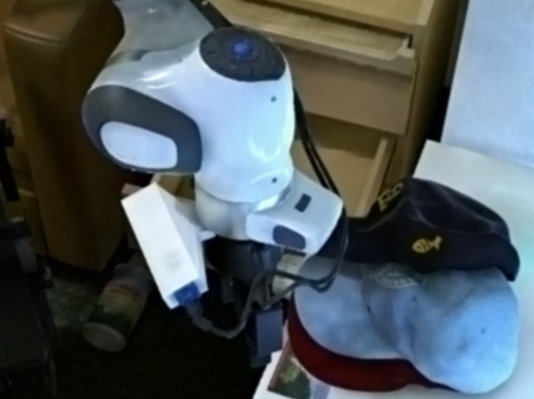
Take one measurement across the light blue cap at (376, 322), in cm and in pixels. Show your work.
Real span ≈ 24.3 cm
Edges: (299, 318), (517, 332)
Apparent span = √((517 - 299)² + (332 - 318)²) = 218 px
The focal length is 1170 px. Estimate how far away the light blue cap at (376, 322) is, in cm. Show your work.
Distance = focal length · real span / apparent span = 1170 · 24.3 / 218 = 130.4 cm
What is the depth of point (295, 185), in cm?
105.4
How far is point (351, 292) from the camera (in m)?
1.314
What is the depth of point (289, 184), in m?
1.037
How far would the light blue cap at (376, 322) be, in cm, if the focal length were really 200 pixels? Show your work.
Distance = focal length · real span / apparent span = 200 · 24.3 / 218 = 22.3 cm
